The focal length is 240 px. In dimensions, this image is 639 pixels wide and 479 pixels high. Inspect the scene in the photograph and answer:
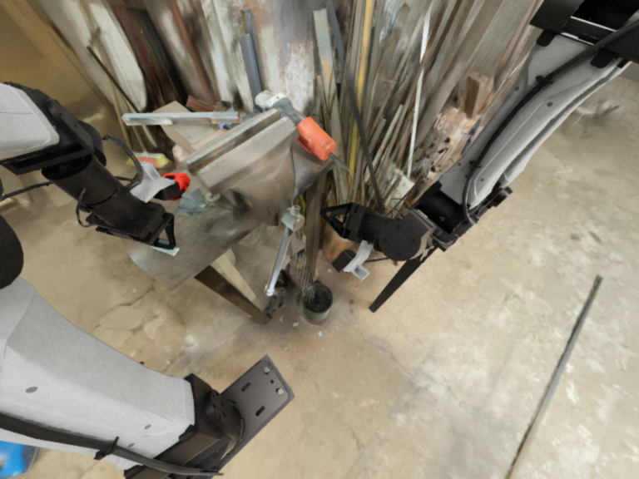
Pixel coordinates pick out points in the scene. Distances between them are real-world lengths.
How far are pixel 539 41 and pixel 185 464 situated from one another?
1.847ft

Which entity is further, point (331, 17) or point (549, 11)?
point (331, 17)

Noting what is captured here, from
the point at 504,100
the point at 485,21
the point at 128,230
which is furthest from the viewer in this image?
the point at 485,21

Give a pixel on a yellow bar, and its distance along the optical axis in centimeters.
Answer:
(360, 77), 77.6 centimeters

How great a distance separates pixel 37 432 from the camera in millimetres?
134

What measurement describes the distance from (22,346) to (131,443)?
0.420 feet

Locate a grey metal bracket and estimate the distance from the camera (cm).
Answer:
(197, 204), 56.3 cm

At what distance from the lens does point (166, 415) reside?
0.21 metres

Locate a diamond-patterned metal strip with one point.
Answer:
(298, 262)

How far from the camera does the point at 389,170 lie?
1301mm

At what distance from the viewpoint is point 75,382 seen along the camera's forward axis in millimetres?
146

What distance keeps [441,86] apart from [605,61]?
111.2 cm

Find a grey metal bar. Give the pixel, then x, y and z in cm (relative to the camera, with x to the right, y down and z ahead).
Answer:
(220, 116), at (-23.1, -28.7, 54.6)

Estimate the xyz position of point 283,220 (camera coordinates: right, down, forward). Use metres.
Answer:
(-0.075, -0.039, 0.489)

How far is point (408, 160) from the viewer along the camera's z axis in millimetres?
1271

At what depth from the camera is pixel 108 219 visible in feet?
1.18

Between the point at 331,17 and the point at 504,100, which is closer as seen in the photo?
the point at 504,100

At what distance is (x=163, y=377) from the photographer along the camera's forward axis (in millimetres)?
229

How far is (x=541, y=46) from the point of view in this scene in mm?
214

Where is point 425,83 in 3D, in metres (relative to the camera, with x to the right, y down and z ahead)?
(0.494, -0.726, 1.095)

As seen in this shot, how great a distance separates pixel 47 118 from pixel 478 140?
473 millimetres
